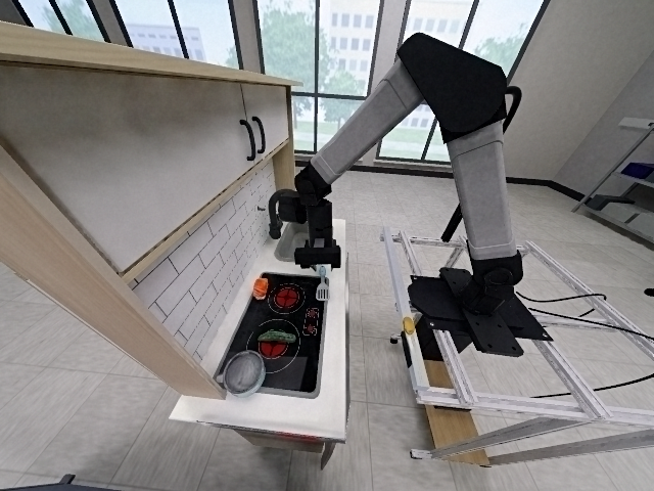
The distance from the camera to the cupboard door at (268,119) is 43.5 centimetres.
From the camera's viewpoint, the farther of the surface at (563,390) and the surface at (107,445) is the surface at (563,390).
Relative to the camera, the surface at (143,347) sits at a depth of 21.2 centimetres.
The distance between the lens and the surface at (352,296) is 133.9 centimetres.
